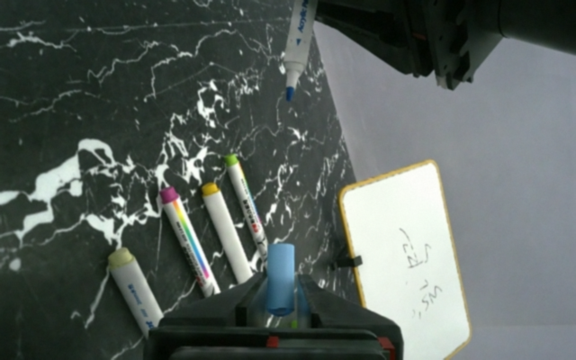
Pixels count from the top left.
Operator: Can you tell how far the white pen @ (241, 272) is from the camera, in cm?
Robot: Roughly 29.0 cm
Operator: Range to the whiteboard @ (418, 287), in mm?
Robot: Roughly 563 mm
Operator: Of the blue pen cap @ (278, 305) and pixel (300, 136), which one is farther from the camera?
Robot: Pixel (300, 136)
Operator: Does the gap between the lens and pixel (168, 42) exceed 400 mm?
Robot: No
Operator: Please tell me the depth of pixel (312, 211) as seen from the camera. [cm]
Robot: Roughly 47.0 cm
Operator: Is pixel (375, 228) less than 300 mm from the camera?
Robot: No
